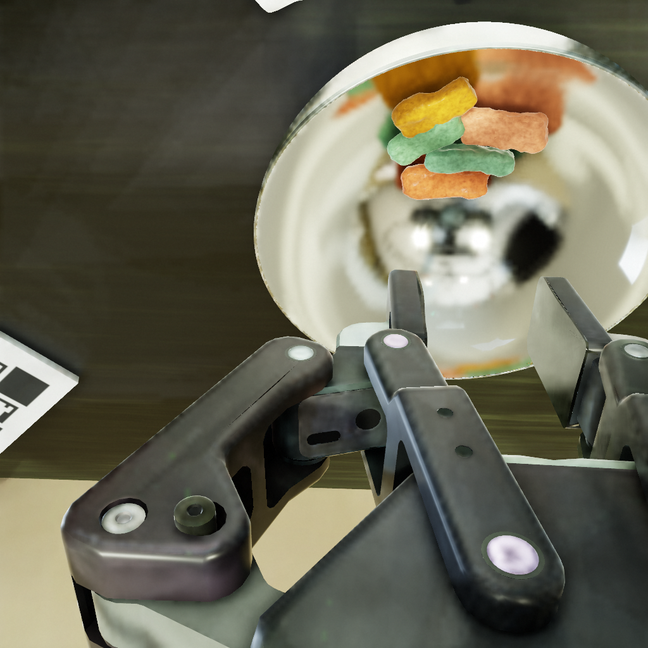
Question: Operator question: how far should I jog the arm left/right and up/down to center on the orange-pink gummy sweet at (501, 122)?
(a) right by 1.6 centimetres / down by 3.6 centimetres
(b) right by 1.6 centimetres / up by 3.6 centimetres
Answer: (b)

Question: Quick one: fingertip distance to the green gummy sweet at (442, 138)?
(a) 15.9 centimetres
(b) 7.5 centimetres
(c) 33.5 centimetres
Answer: (b)

Question: what in-plane offset gets the end effector aligned with the yellow-orange gummy sweet at (449, 97) in the wrist cam view
(a) left by 0.2 centimetres / up by 4.4 centimetres
(b) left by 0.2 centimetres / down by 4.4 centimetres
Answer: (a)

Question: In the approach direction, what's the distance between the fingertips and the orange-pink gummy sweet at (501, 122)?
(a) 3.5 centimetres
(b) 6.3 centimetres
Answer: (b)

Question: Is the spot at (348, 476) further left than the gripper is?
(a) Yes
(b) No
Answer: (a)

Question: The spot at (123, 61) sits on which side of the fingers, left or right?
(a) left
(b) right
Answer: (a)

Question: Compute the distance from the fingertips to the spot at (551, 35).
(a) 3.3 centimetres
(b) 14.0 centimetres
(c) 6.8 centimetres
Answer: (c)

